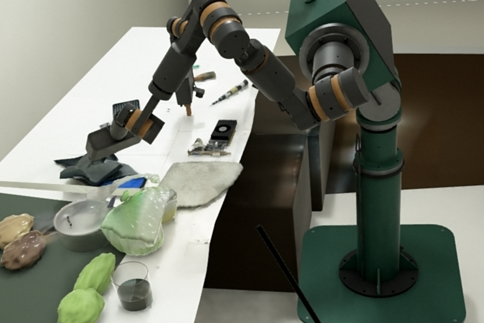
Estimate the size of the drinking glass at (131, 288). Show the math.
Real span ≈ 11.4 cm
Edge pixels: (126, 262), (136, 311)
Apparent span = √((136 − 126)² + (311 − 262)²) = 50 px
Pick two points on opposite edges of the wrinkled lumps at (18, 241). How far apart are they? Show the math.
Real span ≈ 11.0 cm
Edge pixels: (1, 249), (40, 232)
Apparent span = √((40 − 1)² + (249 − 232)²) = 43 px
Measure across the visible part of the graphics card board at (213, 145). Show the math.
Real span ≈ 13.6 cm
Edge pixels: (187, 153), (231, 141)
Apparent span = √((231 − 187)² + (153 − 141)²) = 46 px
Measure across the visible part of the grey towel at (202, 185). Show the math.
Real span ≈ 20.2 cm
Edge pixels: (158, 185), (231, 185)
Apparent span = 231 − 158 = 73 px
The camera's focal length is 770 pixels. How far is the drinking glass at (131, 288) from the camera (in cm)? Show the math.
Depth = focal length × real span / apparent span = 770 × 11.4 / 50 = 175.6 cm
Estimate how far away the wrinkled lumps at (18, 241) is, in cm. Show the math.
Depth = focal length × real span / apparent span = 770 × 11.0 / 43 = 197.0 cm
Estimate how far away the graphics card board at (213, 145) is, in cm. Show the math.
Depth = focal length × real span / apparent span = 770 × 13.6 / 46 = 227.7 cm
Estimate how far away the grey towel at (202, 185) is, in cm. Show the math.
Depth = focal length × real span / apparent span = 770 × 20.2 / 73 = 213.1 cm
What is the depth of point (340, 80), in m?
1.67
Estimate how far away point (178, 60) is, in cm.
157.7
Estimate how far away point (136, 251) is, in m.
1.86
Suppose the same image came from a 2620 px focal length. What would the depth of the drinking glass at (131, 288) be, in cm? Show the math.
Depth = focal length × real span / apparent span = 2620 × 11.4 / 50 = 597.4 cm
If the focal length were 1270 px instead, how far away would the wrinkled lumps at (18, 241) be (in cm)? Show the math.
Depth = focal length × real span / apparent span = 1270 × 11.0 / 43 = 324.9 cm
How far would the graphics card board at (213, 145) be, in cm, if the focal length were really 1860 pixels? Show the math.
Depth = focal length × real span / apparent span = 1860 × 13.6 / 46 = 549.9 cm
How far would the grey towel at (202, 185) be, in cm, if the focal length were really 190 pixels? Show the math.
Depth = focal length × real span / apparent span = 190 × 20.2 / 73 = 52.6 cm
